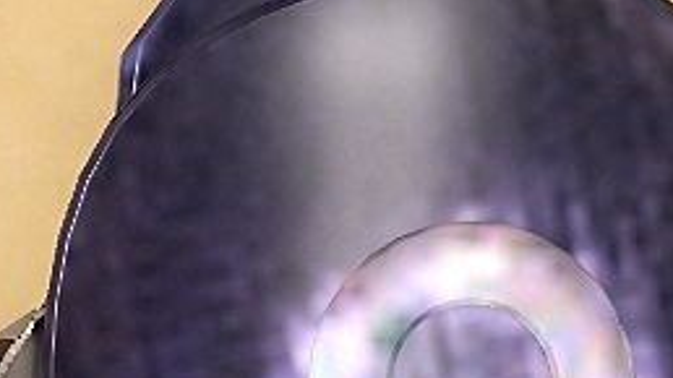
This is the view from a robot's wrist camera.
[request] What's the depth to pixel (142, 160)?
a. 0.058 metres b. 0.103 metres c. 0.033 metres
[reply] b.
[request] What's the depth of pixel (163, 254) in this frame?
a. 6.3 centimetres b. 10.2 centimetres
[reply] b.
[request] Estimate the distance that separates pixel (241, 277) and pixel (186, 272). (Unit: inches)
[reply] 0.2 inches
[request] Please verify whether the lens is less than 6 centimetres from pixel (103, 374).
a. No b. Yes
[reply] a.
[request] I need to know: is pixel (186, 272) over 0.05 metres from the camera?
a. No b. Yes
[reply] b.
